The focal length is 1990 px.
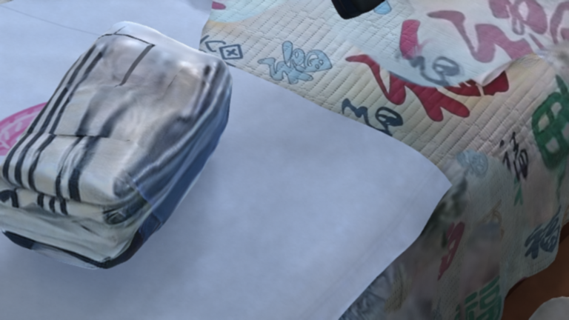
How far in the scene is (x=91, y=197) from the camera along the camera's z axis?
1926 millimetres

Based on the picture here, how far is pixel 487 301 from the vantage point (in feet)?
7.743

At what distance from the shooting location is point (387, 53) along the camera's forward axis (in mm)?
2347

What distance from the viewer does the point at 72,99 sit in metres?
2.021

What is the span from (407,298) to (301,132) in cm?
22.1

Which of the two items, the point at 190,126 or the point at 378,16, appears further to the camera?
the point at 378,16

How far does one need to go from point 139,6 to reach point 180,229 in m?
0.395

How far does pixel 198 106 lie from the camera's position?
2043 millimetres

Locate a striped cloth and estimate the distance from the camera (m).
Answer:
[139,128], 1.986 m

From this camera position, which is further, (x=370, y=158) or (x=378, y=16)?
(x=378, y=16)

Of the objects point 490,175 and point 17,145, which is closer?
point 17,145

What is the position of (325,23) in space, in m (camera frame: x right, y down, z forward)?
(0.049, -0.164, 2.387)

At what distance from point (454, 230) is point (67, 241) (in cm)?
47.0

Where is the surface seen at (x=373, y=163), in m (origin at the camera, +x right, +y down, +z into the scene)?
(0.097, 0.004, 2.176)

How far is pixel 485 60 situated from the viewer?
7.702 ft

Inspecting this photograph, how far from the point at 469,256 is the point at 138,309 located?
18.75 inches

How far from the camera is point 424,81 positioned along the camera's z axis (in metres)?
2.311

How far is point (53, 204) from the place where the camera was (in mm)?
1950
